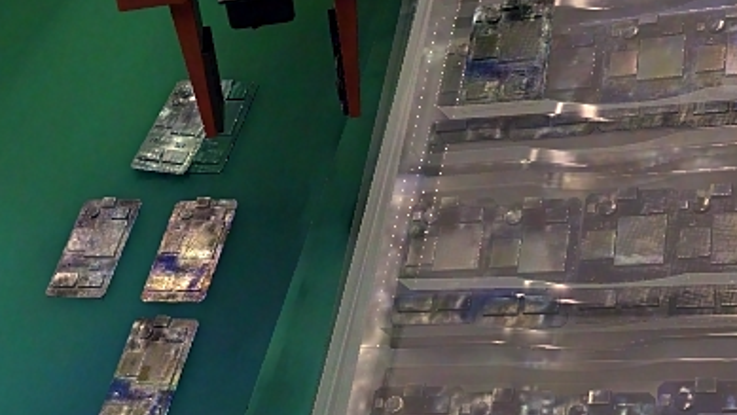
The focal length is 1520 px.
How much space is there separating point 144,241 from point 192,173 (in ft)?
0.145

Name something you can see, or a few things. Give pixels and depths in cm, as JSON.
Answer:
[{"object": "circuit board", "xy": [220, 152], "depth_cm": 76.6}]

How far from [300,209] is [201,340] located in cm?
8.1

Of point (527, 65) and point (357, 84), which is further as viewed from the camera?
point (527, 65)

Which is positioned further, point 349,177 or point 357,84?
point 349,177

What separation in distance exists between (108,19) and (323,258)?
24.8 centimetres

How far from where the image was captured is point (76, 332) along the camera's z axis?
72.7 cm

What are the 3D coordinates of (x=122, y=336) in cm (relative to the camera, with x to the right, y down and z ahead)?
(-11.7, 6.1, 71.5)

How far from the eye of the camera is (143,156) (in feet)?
2.553

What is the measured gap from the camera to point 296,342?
0.678 meters

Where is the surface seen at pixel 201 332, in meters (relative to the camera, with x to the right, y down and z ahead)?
(-0.077, 0.058, 0.700)

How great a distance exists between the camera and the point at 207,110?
59.5 centimetres

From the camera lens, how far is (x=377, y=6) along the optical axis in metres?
0.798

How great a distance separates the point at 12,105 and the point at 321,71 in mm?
191

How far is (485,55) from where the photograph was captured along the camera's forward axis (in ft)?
2.110

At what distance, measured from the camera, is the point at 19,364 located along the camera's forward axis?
72.6 centimetres

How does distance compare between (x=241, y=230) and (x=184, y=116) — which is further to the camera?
(x=184, y=116)

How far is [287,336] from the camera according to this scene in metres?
0.682
